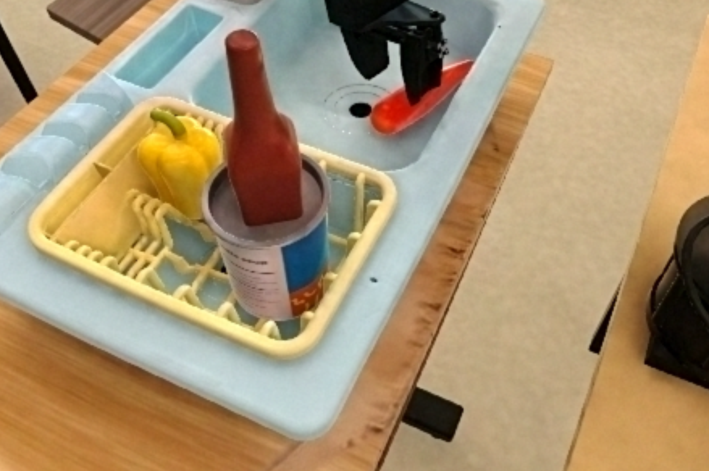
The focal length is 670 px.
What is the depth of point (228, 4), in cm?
52.0
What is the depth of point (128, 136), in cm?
42.1
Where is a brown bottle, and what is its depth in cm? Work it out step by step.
Location: (257, 137)
Opposite edges: (224, 130), (292, 121)
Apparent span = √((292 - 224)² + (130 - 121)²) = 69 px
Real span ≈ 3.2 cm
Distance = focal length × real span / apparent span = 670 × 3.2 / 69 = 31.1 cm
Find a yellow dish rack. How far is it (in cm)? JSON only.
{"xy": [91, 226], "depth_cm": 38.5}
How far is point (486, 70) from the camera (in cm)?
47.4
